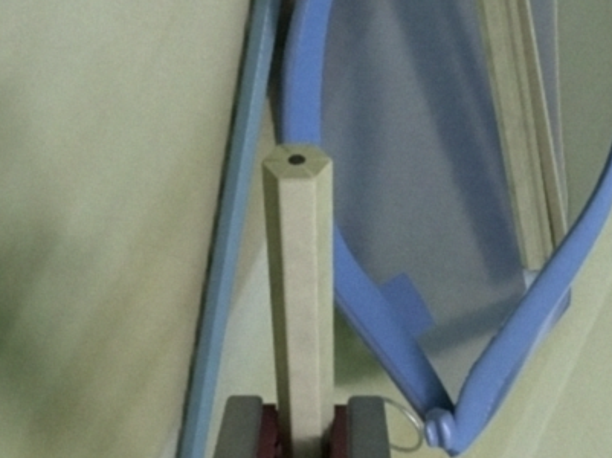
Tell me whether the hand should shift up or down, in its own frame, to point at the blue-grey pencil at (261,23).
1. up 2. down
1.
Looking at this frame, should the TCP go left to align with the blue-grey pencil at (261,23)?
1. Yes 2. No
1.
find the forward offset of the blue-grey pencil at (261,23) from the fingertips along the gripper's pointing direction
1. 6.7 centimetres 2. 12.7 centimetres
2.
